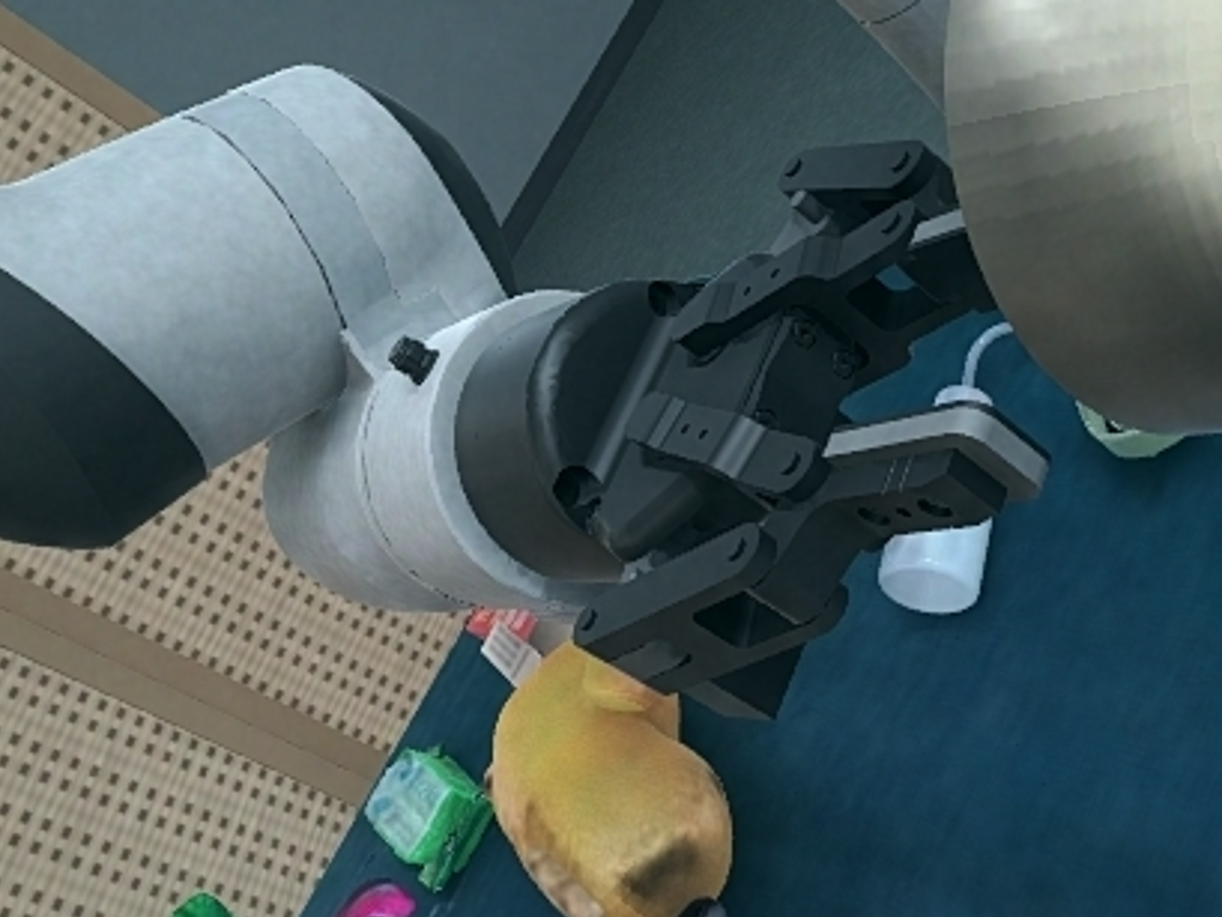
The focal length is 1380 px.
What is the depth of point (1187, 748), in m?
0.529
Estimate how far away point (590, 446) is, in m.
0.326
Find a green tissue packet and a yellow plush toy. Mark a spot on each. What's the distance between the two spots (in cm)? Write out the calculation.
Green tissue packet: at (419, 831), depth: about 89.5 cm
Yellow plush toy: at (655, 846), depth: about 63.9 cm
Gap in the image plane: about 17.3 cm
Depth gap = 89.5 - 63.9 = 25.6 cm
Straight-line distance = sqrt(gap in the image plane^2 + depth gap^2) = sqrt(17.3^2 + 25.6^2) = 30.9 cm
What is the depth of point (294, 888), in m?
1.386
